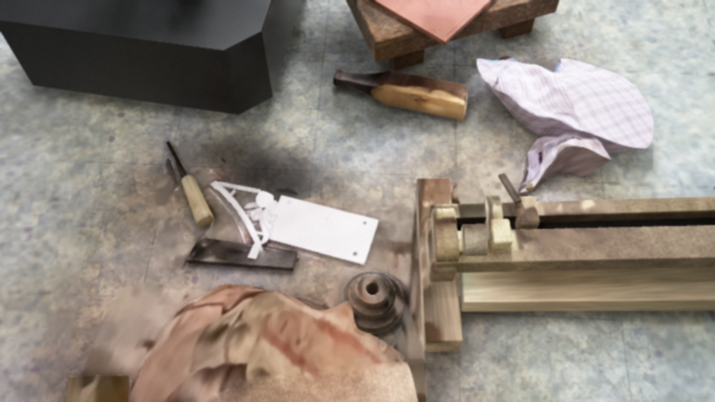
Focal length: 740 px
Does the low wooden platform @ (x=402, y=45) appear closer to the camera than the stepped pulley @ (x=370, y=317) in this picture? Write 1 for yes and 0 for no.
0

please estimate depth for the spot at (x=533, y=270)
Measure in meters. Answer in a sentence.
The picture puts the spot at (x=533, y=270) at a depth of 1.39 metres.

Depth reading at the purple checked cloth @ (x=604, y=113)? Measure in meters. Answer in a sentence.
The camera is separated from the purple checked cloth @ (x=604, y=113) by 1.56 metres.

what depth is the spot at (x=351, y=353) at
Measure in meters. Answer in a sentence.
Along the camera's viewing axis, the spot at (x=351, y=353) is 1.36 metres out.

